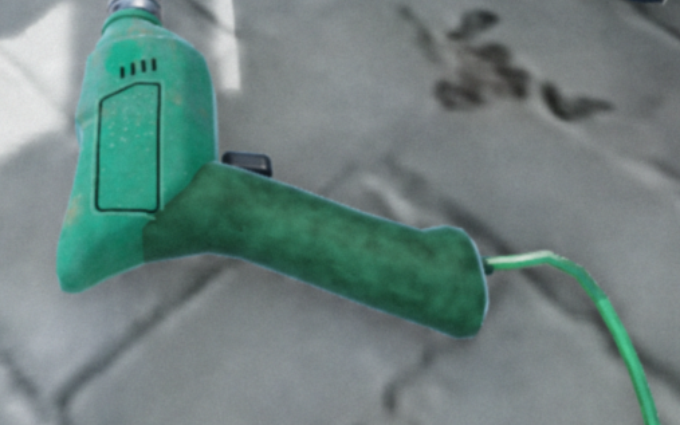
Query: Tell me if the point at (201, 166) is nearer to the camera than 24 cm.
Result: No
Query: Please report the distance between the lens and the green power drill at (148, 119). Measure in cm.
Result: 39.3 cm
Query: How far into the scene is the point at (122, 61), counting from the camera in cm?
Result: 41.6 cm
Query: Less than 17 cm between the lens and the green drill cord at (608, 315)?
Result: No
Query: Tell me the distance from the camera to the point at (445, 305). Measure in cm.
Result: 37.6 cm
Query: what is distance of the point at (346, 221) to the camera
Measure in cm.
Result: 38.9 cm
